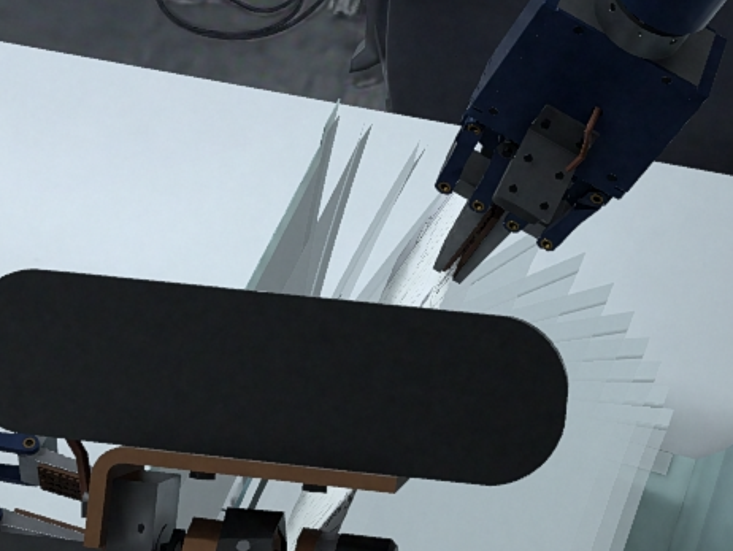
* **spatial distance the surface at x=184, y=246 to the surface at x=167, y=119 (metres):** 0.13
* **farther from lens, the surface at x=70, y=184 or the surface at x=449, y=450:** surface at x=70, y=184
* **distance camera to the surface at x=648, y=38 (metres):** 0.86
* **sensor-to-surface at x=167, y=119 distance (metres):** 1.57
* **closer: the surface at x=571, y=19 or the surface at x=605, y=277:** surface at x=571, y=19
